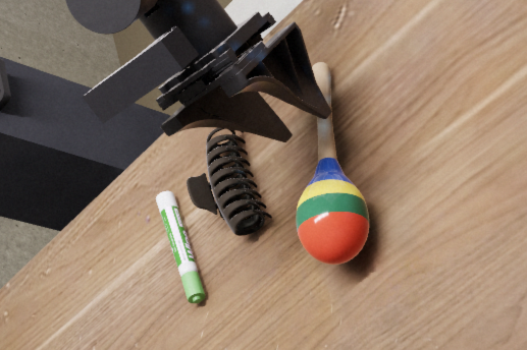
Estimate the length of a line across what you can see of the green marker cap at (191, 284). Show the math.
Real size: about 3.0 cm
Edges: (187, 271), (198, 302)
Size in pixels = sqrt((198 - 187)^2 + (302 - 271)^2) = 33 px
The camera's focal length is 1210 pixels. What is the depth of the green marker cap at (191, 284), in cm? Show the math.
Distance from the camera = focal length * real size / size in pixels = 1210 * 3.0 / 33 = 110.0 cm
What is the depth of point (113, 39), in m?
2.884
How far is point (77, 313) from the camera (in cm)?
123.0
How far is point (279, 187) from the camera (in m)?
1.050
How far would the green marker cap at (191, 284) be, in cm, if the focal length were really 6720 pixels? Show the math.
Distance from the camera = focal length * real size / size in pixels = 6720 * 3.0 / 33 = 610.9 cm
